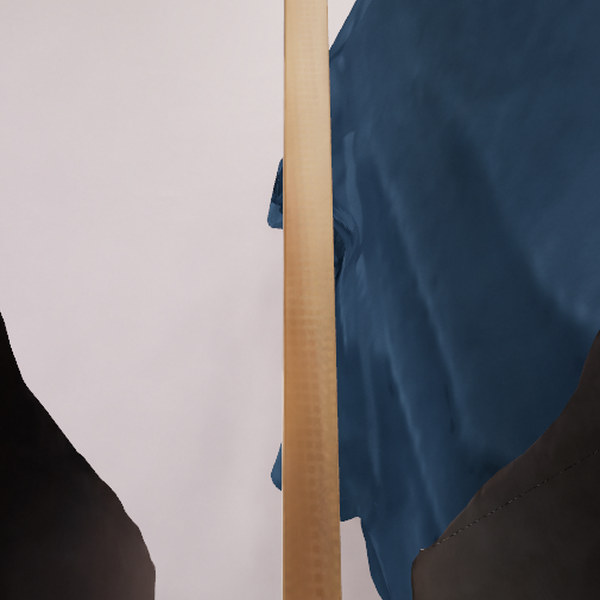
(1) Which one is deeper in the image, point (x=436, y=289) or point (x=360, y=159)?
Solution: point (x=360, y=159)
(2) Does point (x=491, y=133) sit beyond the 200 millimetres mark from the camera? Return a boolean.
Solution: false
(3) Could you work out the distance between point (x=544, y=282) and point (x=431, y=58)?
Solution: 109 millimetres
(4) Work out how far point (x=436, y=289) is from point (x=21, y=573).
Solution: 163 millimetres
